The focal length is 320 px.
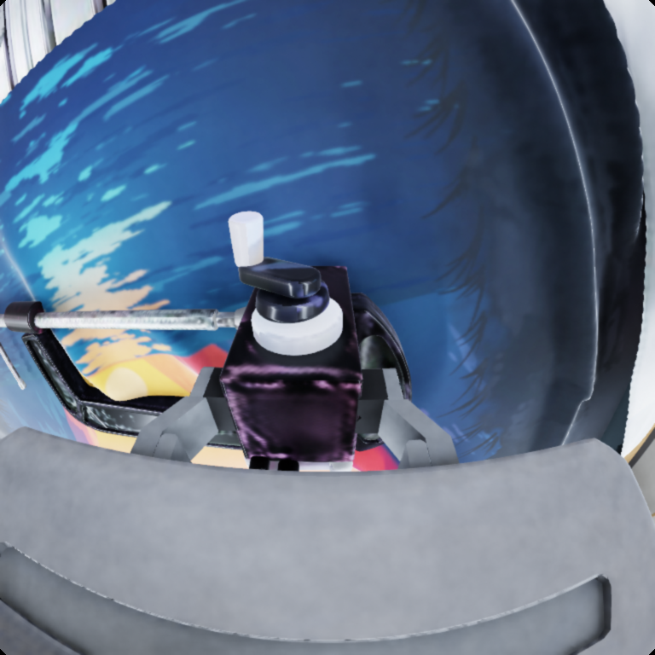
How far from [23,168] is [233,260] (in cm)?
16.5

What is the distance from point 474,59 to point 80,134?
8.10 inches

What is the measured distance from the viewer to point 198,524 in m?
0.05

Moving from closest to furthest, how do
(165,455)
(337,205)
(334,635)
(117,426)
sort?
1. (334,635)
2. (165,455)
3. (337,205)
4. (117,426)

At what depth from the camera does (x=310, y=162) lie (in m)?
0.13

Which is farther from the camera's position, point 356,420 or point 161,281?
point 161,281

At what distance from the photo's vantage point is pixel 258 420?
0.10 metres

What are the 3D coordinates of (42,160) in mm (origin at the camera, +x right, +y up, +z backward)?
(-173, 101, -117)

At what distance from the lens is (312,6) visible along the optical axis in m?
0.09

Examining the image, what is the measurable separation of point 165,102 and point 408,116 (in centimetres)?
11.6

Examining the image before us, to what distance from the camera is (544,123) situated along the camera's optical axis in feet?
0.33

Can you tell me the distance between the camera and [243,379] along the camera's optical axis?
9.2 centimetres

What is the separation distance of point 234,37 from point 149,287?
0.14 m

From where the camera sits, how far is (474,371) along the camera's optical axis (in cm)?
20.6

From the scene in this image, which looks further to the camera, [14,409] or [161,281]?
[14,409]

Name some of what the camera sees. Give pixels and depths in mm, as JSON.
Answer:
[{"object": "dark purple box", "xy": [301, 395], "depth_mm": 95}]

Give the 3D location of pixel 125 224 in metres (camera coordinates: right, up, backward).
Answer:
(-0.113, 0.057, -0.146)

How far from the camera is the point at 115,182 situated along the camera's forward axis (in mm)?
131
